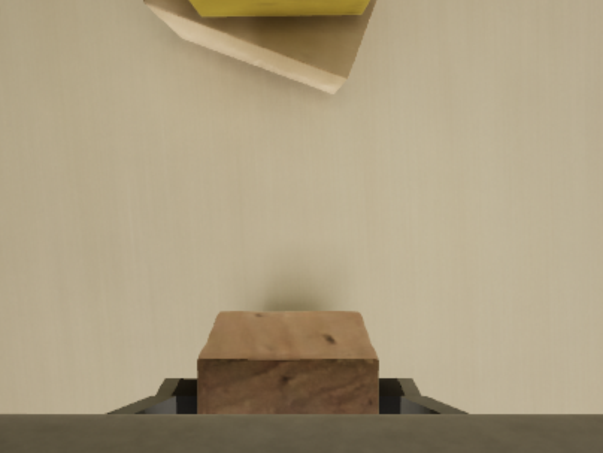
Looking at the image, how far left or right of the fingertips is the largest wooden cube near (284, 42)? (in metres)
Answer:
To be in line with the largest wooden cube near (284, 42), the fingertips should slide 0.002 m left.
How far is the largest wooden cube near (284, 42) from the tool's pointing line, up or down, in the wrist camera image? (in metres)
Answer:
The gripper's vertical error to the largest wooden cube near (284, 42), expressed in its own frame, is 0.119 m up.
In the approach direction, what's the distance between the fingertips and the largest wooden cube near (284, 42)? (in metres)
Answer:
Projected onto the approach axis, the distance from the fingertips to the largest wooden cube near (284, 42) comes to 0.035 m.
